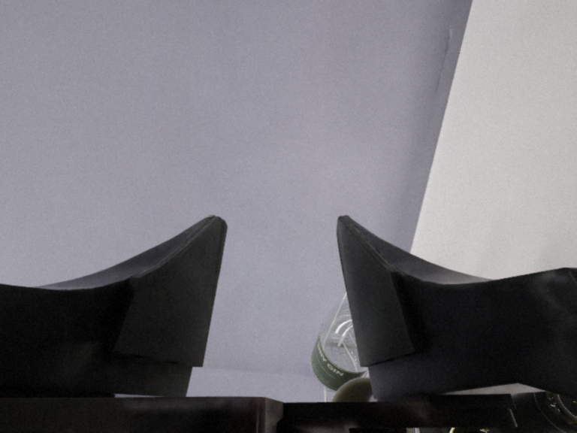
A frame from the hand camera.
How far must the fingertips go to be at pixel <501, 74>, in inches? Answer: 14.5 in.
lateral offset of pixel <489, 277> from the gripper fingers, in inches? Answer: Right: 9.4 in.
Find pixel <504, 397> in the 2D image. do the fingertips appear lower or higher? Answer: Higher.
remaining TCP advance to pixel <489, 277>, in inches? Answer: 1.5 in.
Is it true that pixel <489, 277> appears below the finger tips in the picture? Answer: Yes.
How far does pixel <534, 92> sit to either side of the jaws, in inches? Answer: Right: 10.3 in.
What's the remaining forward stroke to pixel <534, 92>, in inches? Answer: 7.2 in.
